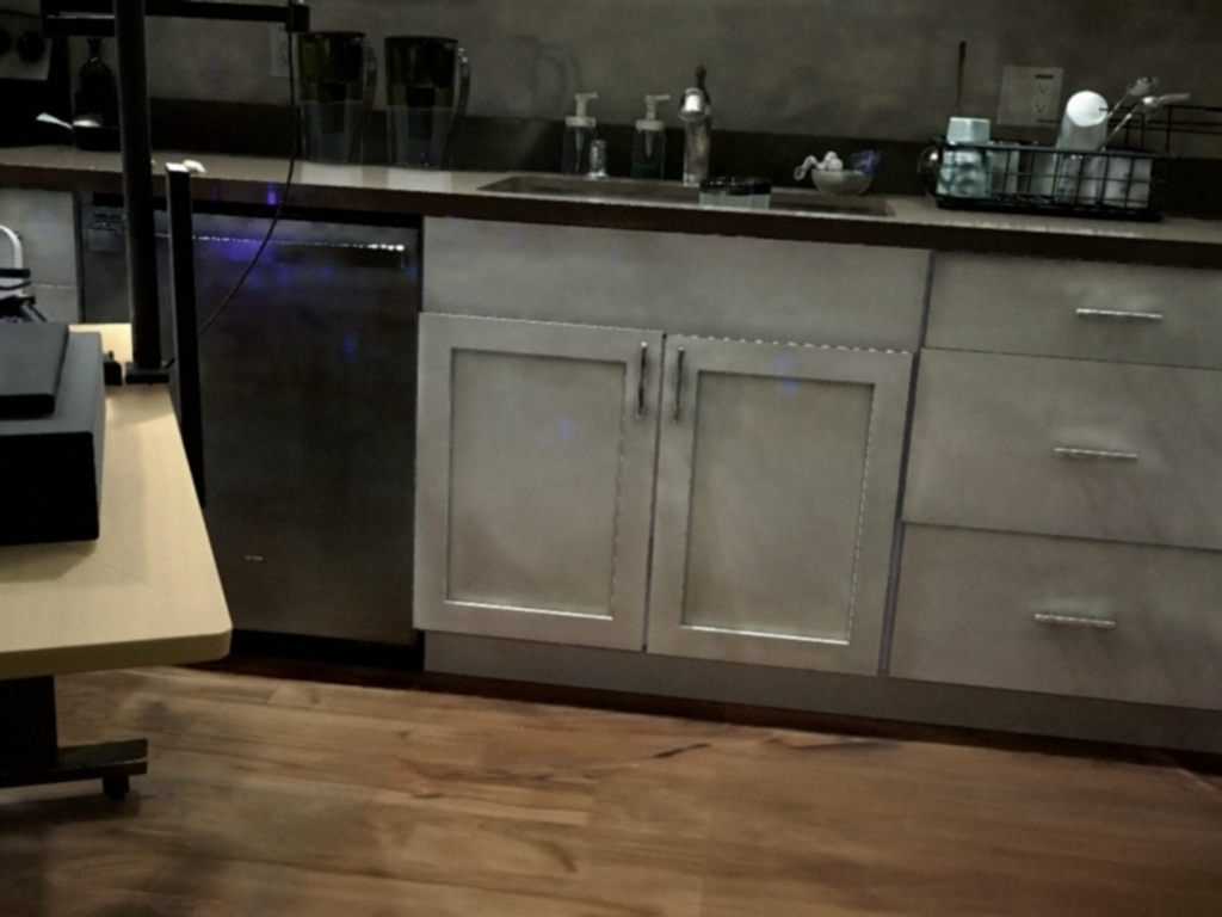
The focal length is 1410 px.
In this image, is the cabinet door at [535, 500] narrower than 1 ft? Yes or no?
no
